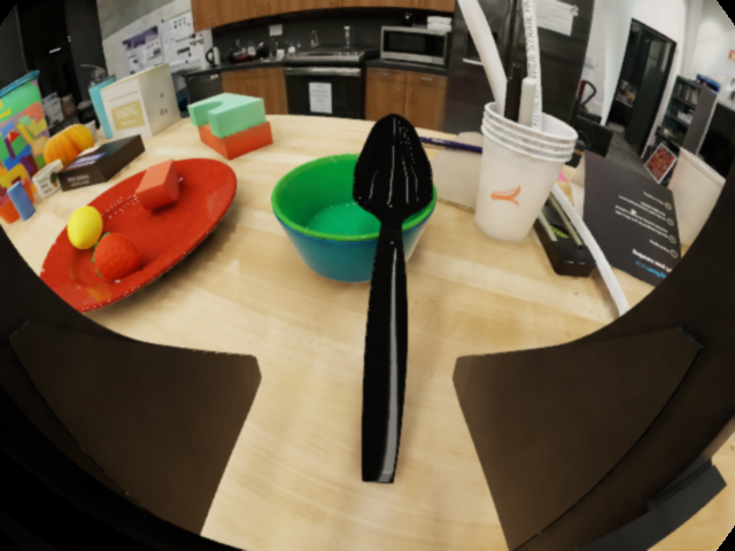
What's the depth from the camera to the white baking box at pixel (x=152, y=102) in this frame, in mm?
It's 483 millimetres away.
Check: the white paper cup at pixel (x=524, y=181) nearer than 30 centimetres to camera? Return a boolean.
true
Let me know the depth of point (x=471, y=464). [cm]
It's about 13.5 centimetres away.
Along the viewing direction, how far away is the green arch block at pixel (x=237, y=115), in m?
The green arch block at pixel (x=237, y=115) sits about 0.350 metres away.
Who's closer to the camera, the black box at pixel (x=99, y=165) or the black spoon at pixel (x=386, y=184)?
The black spoon is closest.
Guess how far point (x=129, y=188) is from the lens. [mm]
Close to 311 millimetres.
